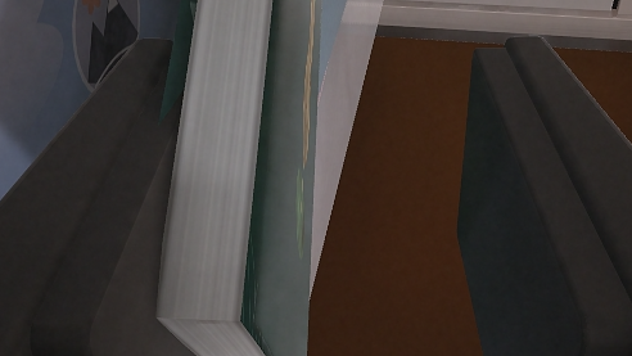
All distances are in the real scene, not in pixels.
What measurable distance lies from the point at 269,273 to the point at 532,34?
2.061 ft

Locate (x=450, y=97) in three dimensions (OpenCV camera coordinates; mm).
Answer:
(106, -64, 596)

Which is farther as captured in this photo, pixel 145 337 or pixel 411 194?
pixel 411 194

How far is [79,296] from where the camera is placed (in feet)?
0.137

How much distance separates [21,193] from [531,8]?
63.4 cm

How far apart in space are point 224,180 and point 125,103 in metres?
0.011

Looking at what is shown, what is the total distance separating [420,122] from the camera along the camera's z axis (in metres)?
0.581

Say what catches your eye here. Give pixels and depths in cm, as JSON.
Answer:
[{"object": "teal book", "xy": [247, 323], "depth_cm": 9.7}]

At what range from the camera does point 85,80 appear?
0.404ft

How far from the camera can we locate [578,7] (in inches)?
24.27

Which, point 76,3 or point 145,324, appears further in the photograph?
point 76,3

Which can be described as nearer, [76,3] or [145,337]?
[145,337]

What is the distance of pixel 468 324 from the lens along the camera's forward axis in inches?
18.29

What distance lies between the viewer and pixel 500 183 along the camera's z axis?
0.197 ft

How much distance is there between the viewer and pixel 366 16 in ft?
1.675

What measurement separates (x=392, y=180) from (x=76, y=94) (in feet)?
1.430

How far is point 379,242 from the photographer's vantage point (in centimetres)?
51.2

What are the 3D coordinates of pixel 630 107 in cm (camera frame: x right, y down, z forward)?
(24.0, -5.4, 56.8)
